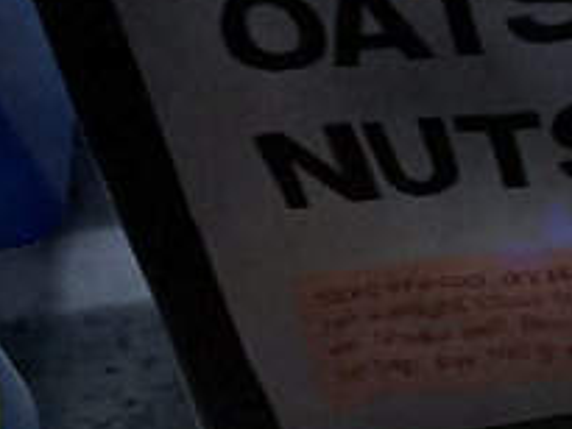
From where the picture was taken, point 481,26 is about 42.2cm away.
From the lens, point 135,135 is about 44.1cm away.
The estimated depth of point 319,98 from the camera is 43.6cm.
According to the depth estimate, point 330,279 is 46.4cm from the camera.
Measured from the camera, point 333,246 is 45.9cm away.
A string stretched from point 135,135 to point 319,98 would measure 2.8cm.
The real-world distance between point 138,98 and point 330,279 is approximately 4.8cm.
